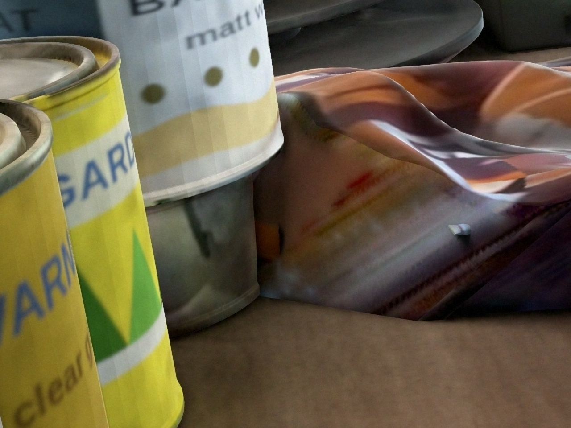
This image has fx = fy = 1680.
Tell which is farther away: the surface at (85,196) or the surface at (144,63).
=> The surface at (144,63).
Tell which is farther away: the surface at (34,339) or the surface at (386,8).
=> The surface at (386,8).
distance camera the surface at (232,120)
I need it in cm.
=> About 52.3 cm.
